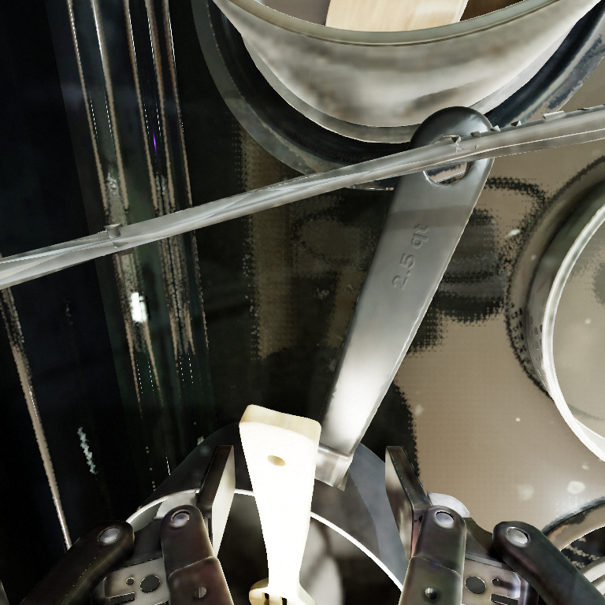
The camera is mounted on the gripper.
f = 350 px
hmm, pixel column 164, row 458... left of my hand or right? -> The side of the gripper that pixel column 164, row 458 is on is the left.
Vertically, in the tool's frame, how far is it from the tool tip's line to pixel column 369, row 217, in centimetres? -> On the wrist cam picture, pixel column 369, row 217 is away from where the fingers aim, vertically, by 11.2 cm up.
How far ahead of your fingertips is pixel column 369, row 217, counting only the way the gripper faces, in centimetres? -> The remaining forward travel before the fingers are even with pixel column 369, row 217 is 8.3 cm.
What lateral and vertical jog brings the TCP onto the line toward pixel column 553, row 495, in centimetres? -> Aiming the tool tip at pixel column 553, row 495 without moving forward requires 17.1 cm right and 7.6 cm down.
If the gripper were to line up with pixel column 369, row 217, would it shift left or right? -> For alignment with pixel column 369, row 217, the direction of travel is right.
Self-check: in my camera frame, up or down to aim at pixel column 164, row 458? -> For the fingers to point right at pixel column 164, row 458, the wrist-cam view says move down.
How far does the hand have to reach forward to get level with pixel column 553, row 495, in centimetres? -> Moving straight along its axis, the tool tip reaches the level of pixel column 553, row 495 after 7.4 cm.
